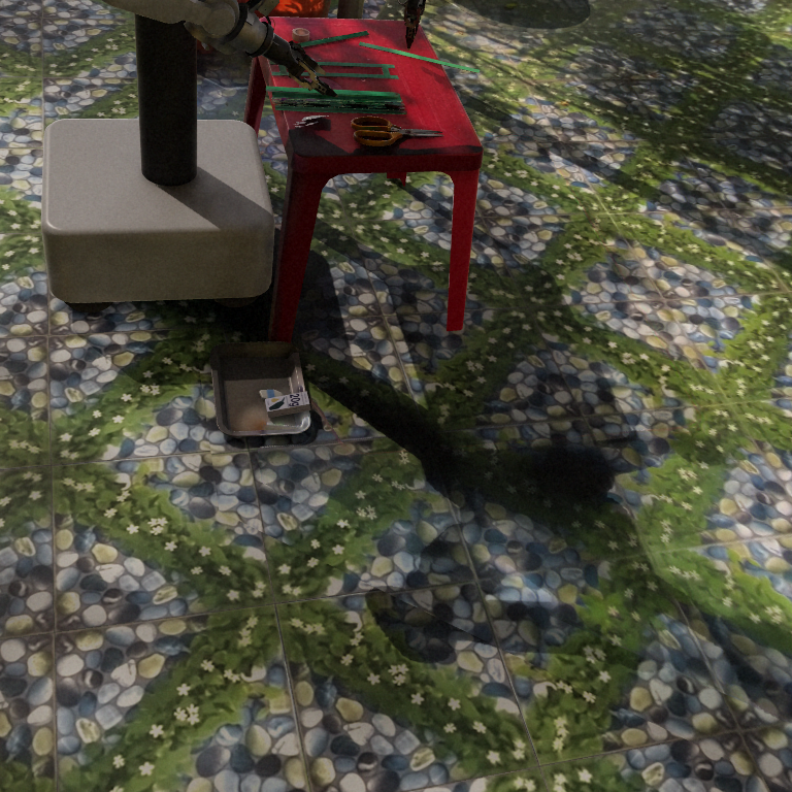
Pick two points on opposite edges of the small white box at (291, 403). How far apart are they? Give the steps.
True span: about 9.5 cm
Edge pixels: (267, 408), (309, 400)
Apparent span = sqrt((309 - 267)^2 + (408 - 400)^2) = 43 px
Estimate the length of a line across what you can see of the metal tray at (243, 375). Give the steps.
True span: about 20.6 cm
Edge pixels: (213, 392), (303, 384)
Apparent span = sqrt((303 - 213)^2 + (392 - 384)^2) = 90 px
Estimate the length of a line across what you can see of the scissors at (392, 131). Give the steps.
True span: about 19.4 cm
Edge pixels: (356, 131), (440, 131)
Apparent span = 440 - 356 = 84 px
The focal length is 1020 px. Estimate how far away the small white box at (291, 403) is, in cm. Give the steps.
Distance from the camera = focal length * true span / apparent span = 1020 * 9.5 / 43 = 225.3 cm
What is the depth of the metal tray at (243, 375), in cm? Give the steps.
Distance from the camera = focal length * true span / apparent span = 1020 * 20.6 / 90 = 233.5 cm
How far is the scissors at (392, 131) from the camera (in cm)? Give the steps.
Distance from the camera = focal length * true span / apparent span = 1020 * 19.4 / 84 = 235.6 cm
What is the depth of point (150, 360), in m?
2.37
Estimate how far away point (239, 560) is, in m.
2.01
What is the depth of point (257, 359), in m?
2.41
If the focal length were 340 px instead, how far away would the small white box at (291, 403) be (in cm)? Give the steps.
Distance from the camera = focal length * true span / apparent span = 340 * 9.5 / 43 = 75.1 cm
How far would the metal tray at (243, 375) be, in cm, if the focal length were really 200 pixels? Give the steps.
Distance from the camera = focal length * true span / apparent span = 200 * 20.6 / 90 = 45.8 cm
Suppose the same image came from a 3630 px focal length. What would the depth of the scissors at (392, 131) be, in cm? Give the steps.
Distance from the camera = focal length * true span / apparent span = 3630 * 19.4 / 84 = 838.4 cm
